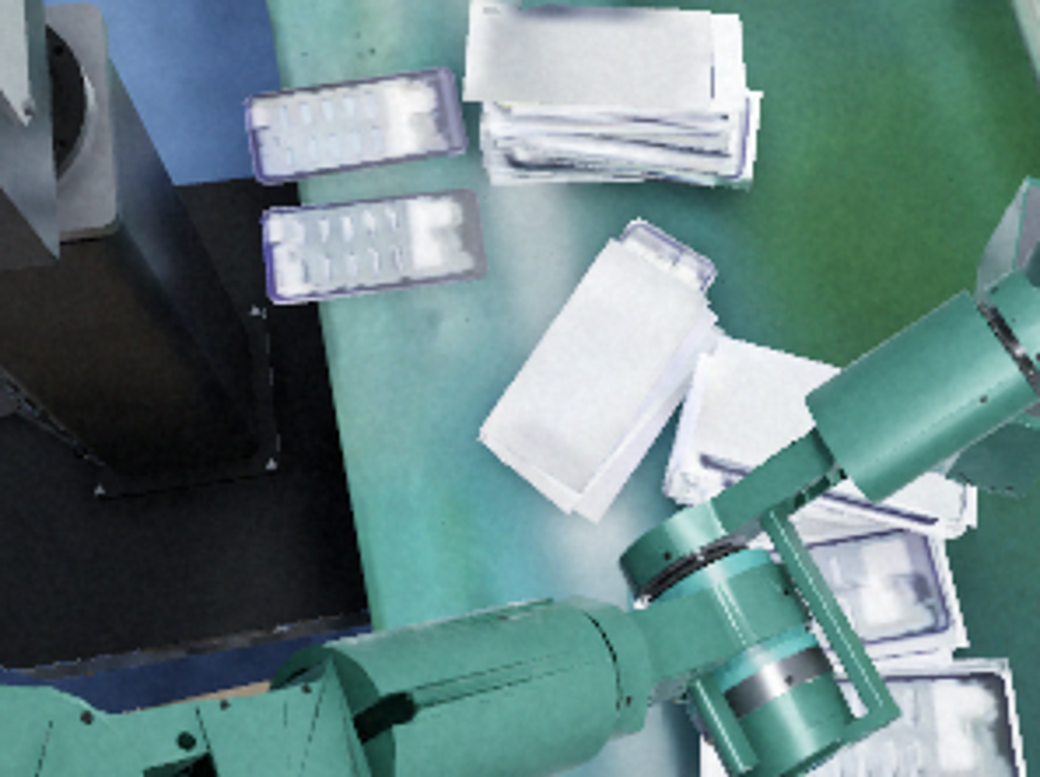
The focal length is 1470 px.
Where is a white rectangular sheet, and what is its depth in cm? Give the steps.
Location: (600, 390)
Edge pixels: (531, 461), (657, 266)
Size in pixels = √((657 - 531)² + (461 - 266)²) = 232 px
Physical size ≈ 17.7 cm
Distance = focal length · physical size / size in pixels = 1470 · 17.7 / 232 = 112.2 cm
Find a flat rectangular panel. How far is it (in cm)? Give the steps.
Location: (309, 131)
Edge pixels: (248, 141), (458, 108)
Size in pixels = √((458 - 248)² + (141 - 108)²) = 213 px
Physical size ≈ 16.2 cm
Distance = focal length · physical size / size in pixels = 1470 · 16.2 / 213 = 111.8 cm
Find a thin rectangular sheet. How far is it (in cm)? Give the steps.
Location: (611, 71)
Edge pixels: (466, 50), (710, 61)
Size in pixels = √((710 - 466)² + (61 - 50)²) = 244 px
Physical size ≈ 18.2 cm
Distance = focal length · physical size / size in pixels = 1470 · 18.2 / 244 = 109.6 cm
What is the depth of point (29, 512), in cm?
139.7
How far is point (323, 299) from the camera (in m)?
1.105
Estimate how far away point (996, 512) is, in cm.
112.5
